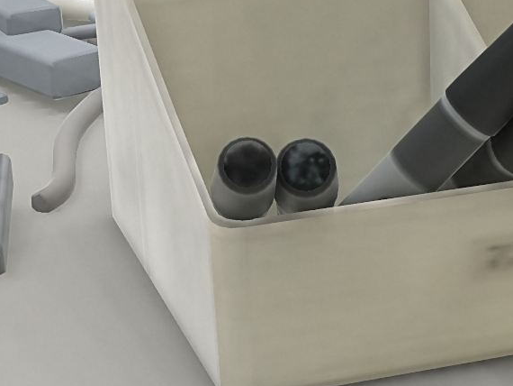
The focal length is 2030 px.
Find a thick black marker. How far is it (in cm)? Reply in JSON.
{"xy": [427, 142], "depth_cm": 58.3}
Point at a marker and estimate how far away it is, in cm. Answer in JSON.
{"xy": [253, 175], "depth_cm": 53.9}
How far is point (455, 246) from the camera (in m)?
0.594
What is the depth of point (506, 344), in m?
0.611
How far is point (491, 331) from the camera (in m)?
0.608
